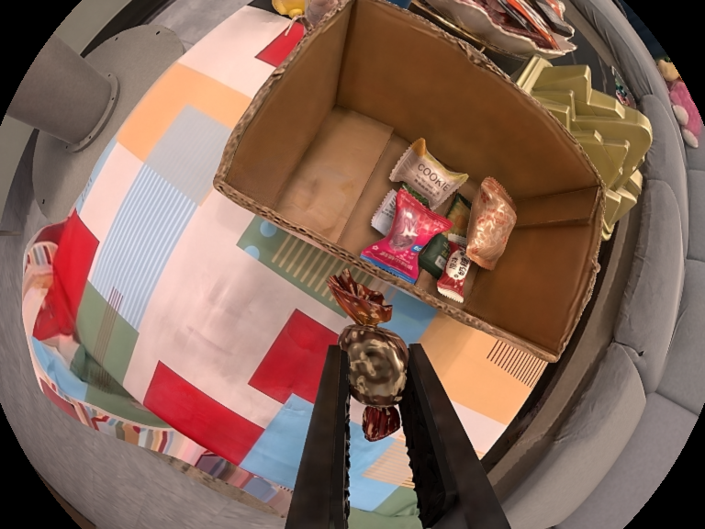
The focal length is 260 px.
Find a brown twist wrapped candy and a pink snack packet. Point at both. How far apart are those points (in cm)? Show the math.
Brown twist wrapped candy: pixel (385, 354), depth ≈ 7.2 cm
Pink snack packet: pixel (406, 246), depth ≈ 22.0 cm
Difference across the image ≈ 5.5 cm
Depth difference = 22.0 - 7.2 = 14.8 cm
Straight-line distance = sqrt(difference across the image^2 + depth difference^2) = sqrt(5.5^2 + 14.8^2) = 15.8 cm
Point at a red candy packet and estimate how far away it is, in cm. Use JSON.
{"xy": [451, 275], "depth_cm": 22.7}
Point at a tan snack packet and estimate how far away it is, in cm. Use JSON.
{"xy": [496, 225], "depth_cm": 20.7}
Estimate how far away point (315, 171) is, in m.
0.24
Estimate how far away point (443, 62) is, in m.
0.13
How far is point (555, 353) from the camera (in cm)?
13.7
